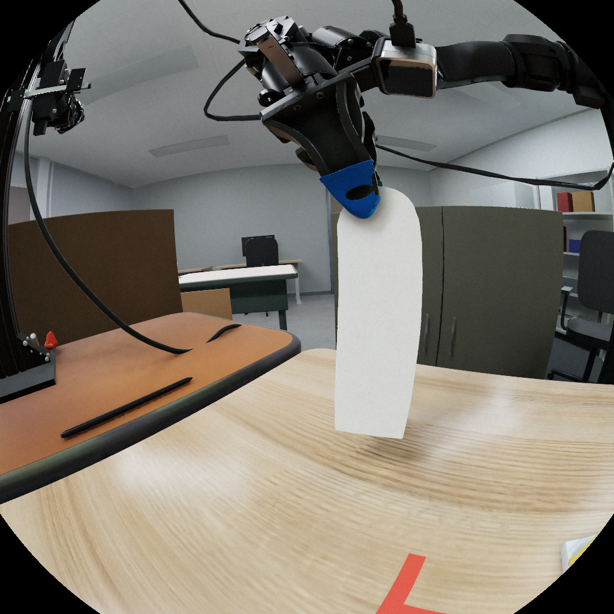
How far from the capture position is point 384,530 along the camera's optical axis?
10.1 centimetres

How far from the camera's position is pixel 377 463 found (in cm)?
15.7

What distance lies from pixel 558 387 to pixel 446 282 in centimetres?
65.9

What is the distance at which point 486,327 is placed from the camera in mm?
730

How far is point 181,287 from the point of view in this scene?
3.177ft

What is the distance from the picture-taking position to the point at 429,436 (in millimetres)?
176

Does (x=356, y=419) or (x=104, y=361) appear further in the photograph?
(x=104, y=361)

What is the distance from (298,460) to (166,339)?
0.38m

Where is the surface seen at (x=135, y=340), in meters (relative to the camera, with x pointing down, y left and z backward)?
(0.067, 0.344, -0.428)

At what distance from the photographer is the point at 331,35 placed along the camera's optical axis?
0.15m

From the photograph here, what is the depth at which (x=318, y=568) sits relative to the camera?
8.1cm

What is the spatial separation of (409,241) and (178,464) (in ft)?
0.73

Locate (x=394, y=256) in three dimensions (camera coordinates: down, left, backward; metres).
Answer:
(-0.027, -0.048, -0.131)

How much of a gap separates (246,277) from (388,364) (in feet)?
2.99

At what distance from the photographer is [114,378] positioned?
0.886 ft

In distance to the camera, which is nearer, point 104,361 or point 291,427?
point 291,427

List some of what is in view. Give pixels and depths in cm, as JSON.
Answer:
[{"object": "thin black stick", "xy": [111, 415], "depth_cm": 18.6}, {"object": "white panel", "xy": [364, 250], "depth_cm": 13.8}]

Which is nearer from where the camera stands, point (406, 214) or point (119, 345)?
point (406, 214)
